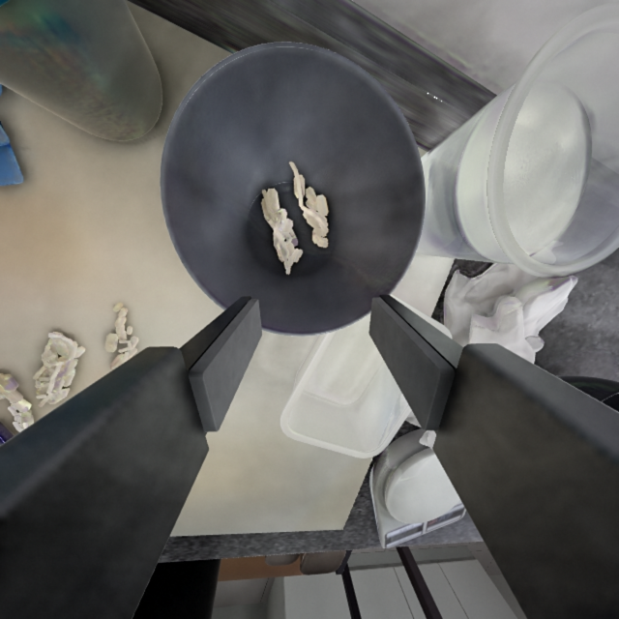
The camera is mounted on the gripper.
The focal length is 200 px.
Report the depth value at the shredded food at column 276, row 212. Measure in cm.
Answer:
approx. 17.3 centimeters
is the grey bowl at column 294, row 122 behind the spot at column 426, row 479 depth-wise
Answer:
no
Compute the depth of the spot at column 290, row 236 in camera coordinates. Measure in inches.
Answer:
approx. 7.0 inches
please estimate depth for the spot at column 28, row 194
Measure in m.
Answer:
approx. 0.152 meters
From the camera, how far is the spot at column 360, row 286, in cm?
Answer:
approx. 15.8 centimeters
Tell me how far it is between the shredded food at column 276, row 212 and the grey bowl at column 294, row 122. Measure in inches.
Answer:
approx. 2.3 inches
